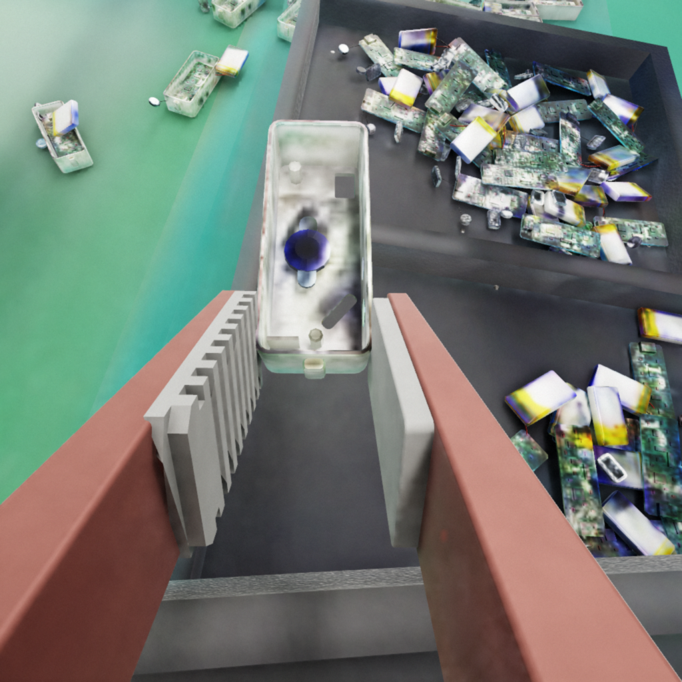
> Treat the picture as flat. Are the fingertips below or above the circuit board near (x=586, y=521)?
Above.
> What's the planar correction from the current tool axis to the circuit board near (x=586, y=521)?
12.3 cm right, 12.6 cm down.
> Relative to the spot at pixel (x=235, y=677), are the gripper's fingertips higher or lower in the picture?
Higher.
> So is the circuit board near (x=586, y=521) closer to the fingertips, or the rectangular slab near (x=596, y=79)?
The circuit board.
